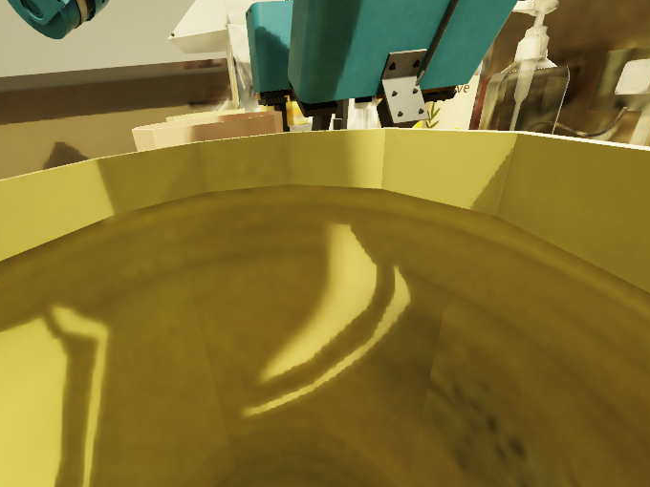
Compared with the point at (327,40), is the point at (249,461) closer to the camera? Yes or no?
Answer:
yes
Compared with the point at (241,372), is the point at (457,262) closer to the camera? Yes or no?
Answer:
yes
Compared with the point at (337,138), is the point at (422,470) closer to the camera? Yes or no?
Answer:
no
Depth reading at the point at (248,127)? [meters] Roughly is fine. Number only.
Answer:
0.13
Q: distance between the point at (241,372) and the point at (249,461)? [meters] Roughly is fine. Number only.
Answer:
0.06
